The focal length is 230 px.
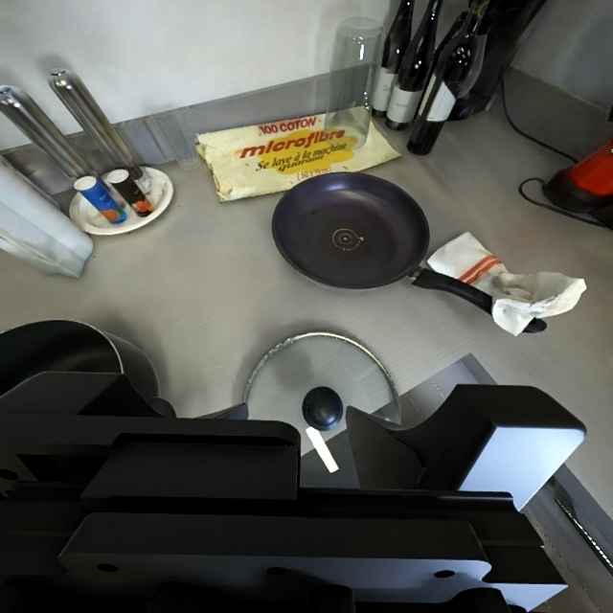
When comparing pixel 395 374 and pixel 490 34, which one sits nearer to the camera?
pixel 395 374

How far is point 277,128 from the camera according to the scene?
2.188ft

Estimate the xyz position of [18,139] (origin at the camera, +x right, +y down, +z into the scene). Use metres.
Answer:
(-0.617, -0.358, 0.484)

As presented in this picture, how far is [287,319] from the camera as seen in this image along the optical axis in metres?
0.426

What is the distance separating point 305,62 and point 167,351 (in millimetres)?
800

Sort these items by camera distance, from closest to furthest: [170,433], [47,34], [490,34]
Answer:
[170,433]
[47,34]
[490,34]

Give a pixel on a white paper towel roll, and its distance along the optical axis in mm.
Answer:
(29, 232), 383 mm

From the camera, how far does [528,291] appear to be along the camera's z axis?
341mm

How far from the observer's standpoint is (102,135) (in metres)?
0.450

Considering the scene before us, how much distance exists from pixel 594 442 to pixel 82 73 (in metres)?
1.117

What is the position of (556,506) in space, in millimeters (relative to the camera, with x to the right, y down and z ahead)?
(457, 364, 412)

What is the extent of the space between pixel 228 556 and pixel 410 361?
41.9cm

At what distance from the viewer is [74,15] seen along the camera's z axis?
1.314 feet

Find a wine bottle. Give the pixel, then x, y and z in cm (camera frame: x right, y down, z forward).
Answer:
(465,49), at (32.2, -52.0, 45.7)

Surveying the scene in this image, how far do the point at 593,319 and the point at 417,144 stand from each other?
0.560m

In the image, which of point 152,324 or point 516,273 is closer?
point 152,324

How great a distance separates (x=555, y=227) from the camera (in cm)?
52.7

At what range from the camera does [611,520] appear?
304 mm

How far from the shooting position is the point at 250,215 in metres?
0.540

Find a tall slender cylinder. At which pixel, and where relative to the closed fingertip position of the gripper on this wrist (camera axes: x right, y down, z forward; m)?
(93, 116), offset (-0.395, -0.428, 0.272)

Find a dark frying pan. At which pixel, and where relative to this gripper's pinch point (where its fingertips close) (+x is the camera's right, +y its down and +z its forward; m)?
(330, 235), offset (0.061, -0.229, 0.350)
